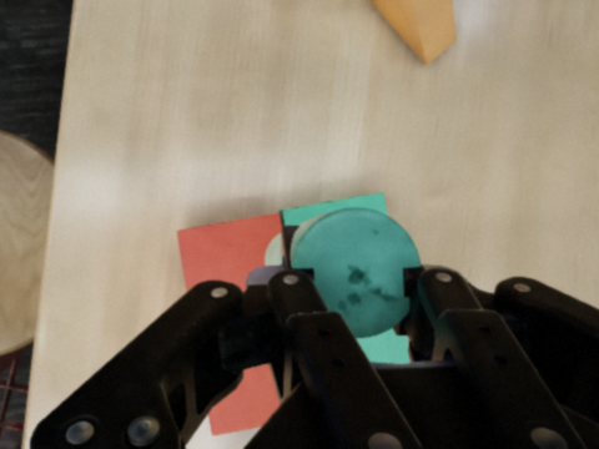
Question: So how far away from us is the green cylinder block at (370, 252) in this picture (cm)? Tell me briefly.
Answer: Roughly 13.6 cm from the viewpoint.

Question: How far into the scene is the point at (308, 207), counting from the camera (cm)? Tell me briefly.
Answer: The point at (308, 207) sits about 33.9 cm away.

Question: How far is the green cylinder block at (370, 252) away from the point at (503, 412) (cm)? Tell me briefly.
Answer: roughly 6.4 cm

